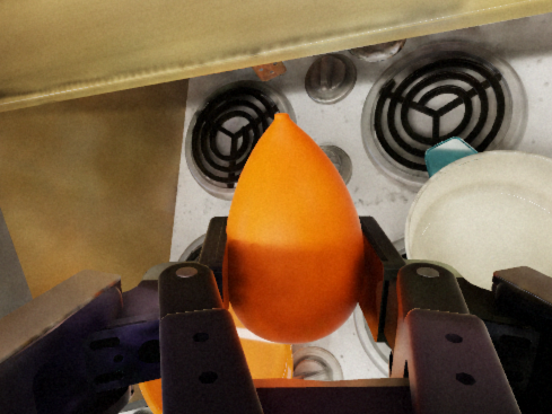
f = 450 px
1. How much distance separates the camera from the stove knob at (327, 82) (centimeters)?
42.8 cm
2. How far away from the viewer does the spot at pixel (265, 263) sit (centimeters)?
11.0 cm
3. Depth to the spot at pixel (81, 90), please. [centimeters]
24.0 cm
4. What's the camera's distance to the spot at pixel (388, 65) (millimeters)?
423 mm
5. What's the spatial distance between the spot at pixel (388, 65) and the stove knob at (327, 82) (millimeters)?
59 mm
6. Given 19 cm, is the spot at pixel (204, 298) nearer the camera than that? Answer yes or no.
Yes
